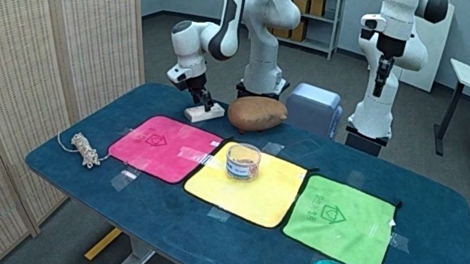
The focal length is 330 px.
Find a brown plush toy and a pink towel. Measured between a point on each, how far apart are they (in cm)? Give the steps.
Brown plush toy: pixel (252, 119), depth ≈ 103.7 cm
Pink towel: pixel (169, 145), depth ≈ 104.4 cm
Offset across the image ≈ 28.0 cm
Depth offset = 104.4 - 103.7 = 0.7 cm
Total distance = sqrt(offset across the image^2 + depth offset^2) = sqrt(28.0^2 + 0.7^2) = 28.0 cm
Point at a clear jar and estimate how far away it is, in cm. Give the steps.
Location: (245, 174)
Edge pixels: (226, 169), (257, 173)
Size in the image = sqrt((257 - 226)^2 + (173 - 169)^2) = 31 px
Real size ≈ 9.0 cm
Distance from the camera = focal length * real size / size in the image = 330 * 9.0 / 31 = 95.8 cm
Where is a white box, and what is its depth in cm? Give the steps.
Location: (197, 116)
Edge pixels: (186, 116), (223, 108)
Size in the image = sqrt((223 - 186)^2 + (116 - 108)^2) = 38 px
Real size ≈ 14.2 cm
Distance from the camera = focal length * real size / size in the image = 330 * 14.2 / 38 = 123.3 cm
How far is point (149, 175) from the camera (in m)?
0.929
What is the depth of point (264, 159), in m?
0.989
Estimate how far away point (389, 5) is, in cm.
60.1
